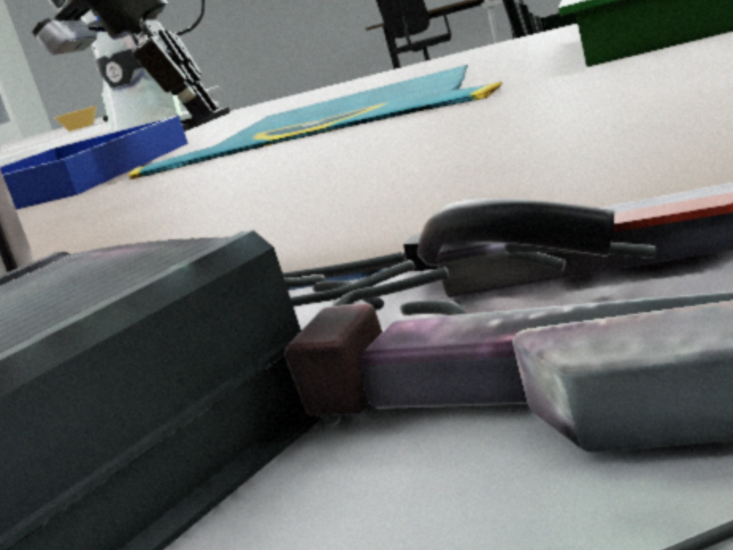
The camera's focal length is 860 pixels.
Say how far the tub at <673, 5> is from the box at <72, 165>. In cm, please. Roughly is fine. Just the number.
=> 67
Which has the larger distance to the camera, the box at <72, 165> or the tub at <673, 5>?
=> box
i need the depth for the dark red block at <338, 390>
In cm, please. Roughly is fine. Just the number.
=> 25
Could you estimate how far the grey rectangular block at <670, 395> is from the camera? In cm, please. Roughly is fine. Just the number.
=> 19
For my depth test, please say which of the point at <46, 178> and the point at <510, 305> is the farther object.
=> point at <46, 178>
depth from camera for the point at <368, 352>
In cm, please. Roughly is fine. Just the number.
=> 25
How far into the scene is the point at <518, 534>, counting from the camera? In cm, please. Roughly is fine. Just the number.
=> 18
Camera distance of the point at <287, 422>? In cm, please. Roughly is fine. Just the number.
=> 26
